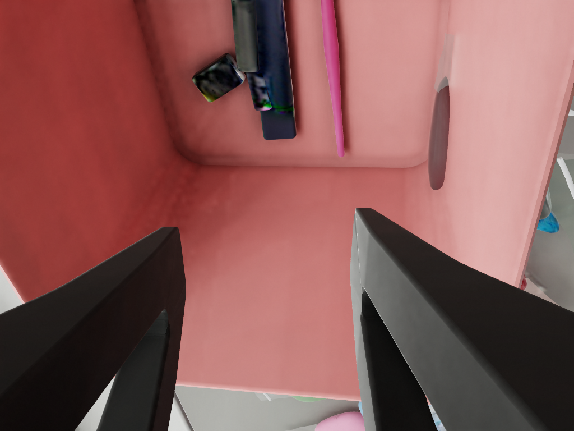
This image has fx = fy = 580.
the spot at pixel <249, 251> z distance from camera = 23.0 centimeters
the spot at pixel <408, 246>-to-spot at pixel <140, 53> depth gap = 15.5 centimeters
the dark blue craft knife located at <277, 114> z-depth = 23.6 centimeters
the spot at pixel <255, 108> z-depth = 23.4 centimeters
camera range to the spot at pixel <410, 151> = 24.7 centimeters
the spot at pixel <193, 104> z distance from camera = 24.7 centimeters
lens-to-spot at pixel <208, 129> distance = 25.5 centimeters
